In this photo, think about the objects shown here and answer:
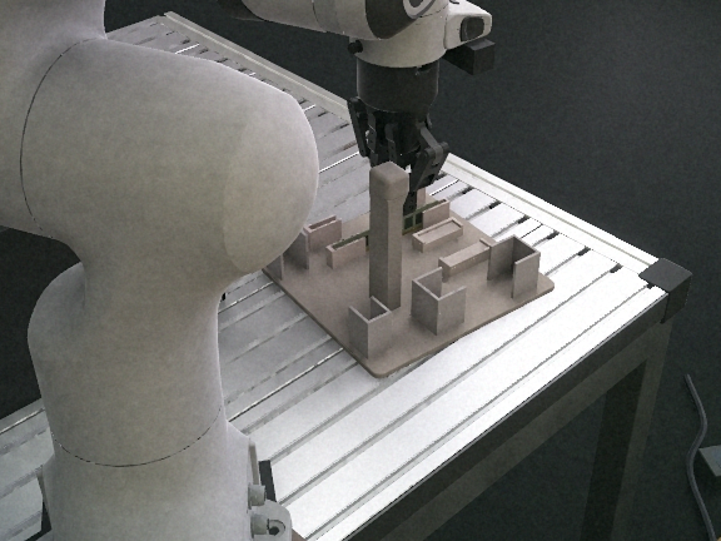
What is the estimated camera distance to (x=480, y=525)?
1.789 metres

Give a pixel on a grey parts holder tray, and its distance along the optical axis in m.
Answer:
(452,283), 1.038 m

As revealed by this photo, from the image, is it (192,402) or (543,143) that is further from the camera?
(543,143)

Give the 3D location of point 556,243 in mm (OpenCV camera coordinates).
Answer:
(202, -28, 1101)

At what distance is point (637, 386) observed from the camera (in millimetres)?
1122

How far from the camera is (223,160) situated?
50.0cm

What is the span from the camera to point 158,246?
52.4 cm

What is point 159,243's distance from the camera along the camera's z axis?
0.523 m

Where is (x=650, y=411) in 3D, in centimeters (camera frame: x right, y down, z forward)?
(31.9, 15.5, 117.1)

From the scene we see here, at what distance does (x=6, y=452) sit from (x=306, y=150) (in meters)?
0.485

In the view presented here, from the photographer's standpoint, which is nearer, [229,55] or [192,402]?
[192,402]

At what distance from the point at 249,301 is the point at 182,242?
1.681ft

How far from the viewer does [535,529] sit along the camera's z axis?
70.13 inches

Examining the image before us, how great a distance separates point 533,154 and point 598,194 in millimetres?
231

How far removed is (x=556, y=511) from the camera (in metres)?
1.811

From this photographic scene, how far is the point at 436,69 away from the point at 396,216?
142 millimetres

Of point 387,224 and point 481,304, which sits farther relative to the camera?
point 481,304

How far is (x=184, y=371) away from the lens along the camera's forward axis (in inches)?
24.62
